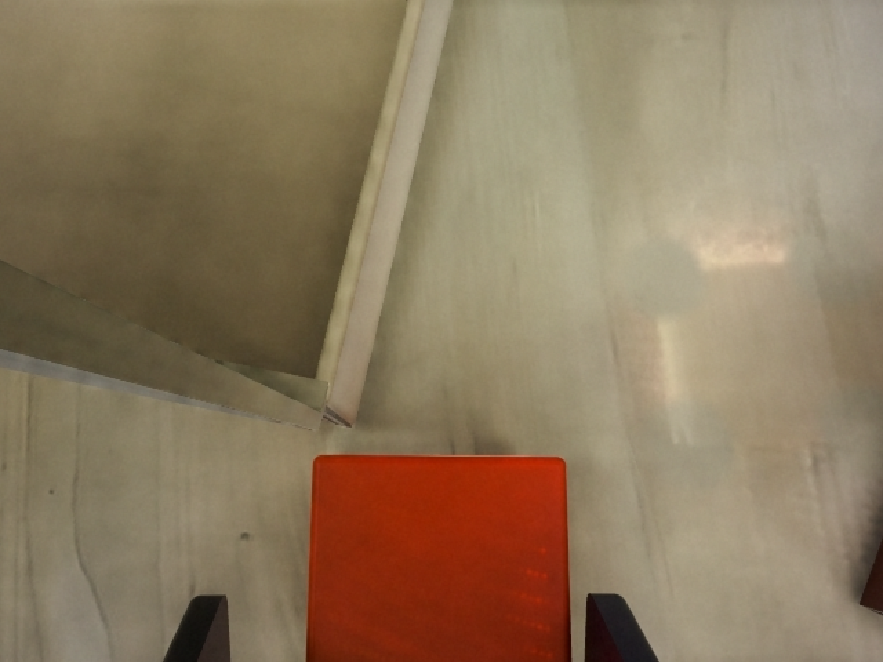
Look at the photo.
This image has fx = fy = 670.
| pre-approach end effector alignment for the spot at 294,647 | Left 0.029 metres, then down 0.030 metres. |
| the spot at 115,488 along-axis distance ahead of gripper | 0.048 metres. |
| the spot at 115,488 side-to-side offset relative to the gripper | Left 0.081 metres. |
| left/right shift for the spot at 509,426 | Right 0.030 metres. |
| the spot at 294,647 observed depth | 0.180 metres. |
| fingertip plane to the spot at 509,426 | 0.051 metres. |
